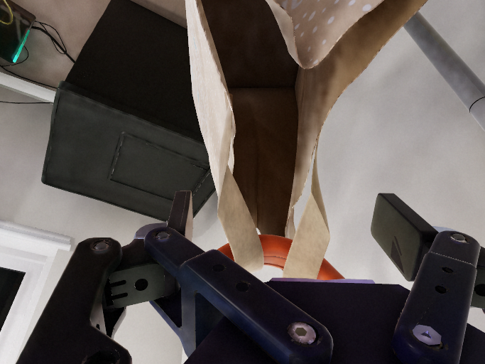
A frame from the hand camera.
Query: Sideways distance, fingertips to the pole at <466, 80>? Answer in cm. Positive means left.
Result: -27.0
Query: How far is pixel <325, 246> from my fingertips? Answer in cm.
Result: 4.8
Query: Need to know: does aligning with pixel <241, 261> require a leftward move of the jaws?
Result: yes
Query: Is the pole at <466, 80> still farther away than 14 cm along the line the tool tip is pointing?
Result: yes
Query: depth of pixel <241, 261>
Answer in cm.
Result: 19.2
Query: In the gripper's frame of reference, is the pole at <466, 80> up or down from the jaws' axis, and how much? Answer in cm. Count down as positive.
Result: -2.9
